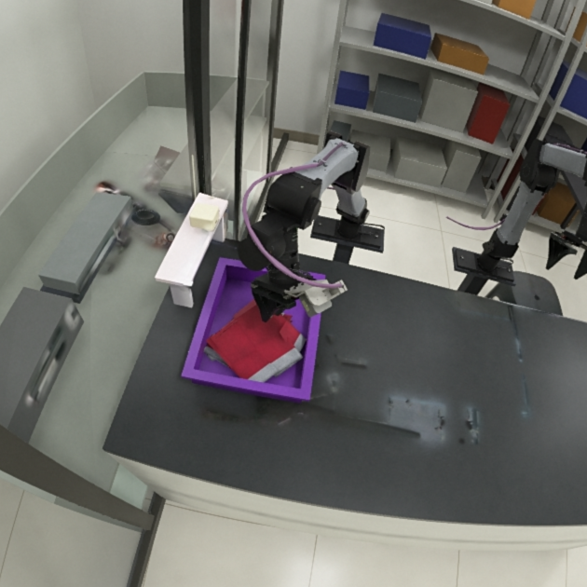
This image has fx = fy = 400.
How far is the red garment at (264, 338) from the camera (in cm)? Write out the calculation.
Real span ≈ 19.3 cm
Edge pixels: (229, 368), (292, 316)
Apparent span = √((292 − 229)² + (368 − 316)²) = 82 px
Depth = focal length × real span ÷ apparent span = 400 × 19.3 ÷ 82 = 94.1 cm
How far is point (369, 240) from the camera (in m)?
1.180
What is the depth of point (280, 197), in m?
0.638
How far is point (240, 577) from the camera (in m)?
1.258
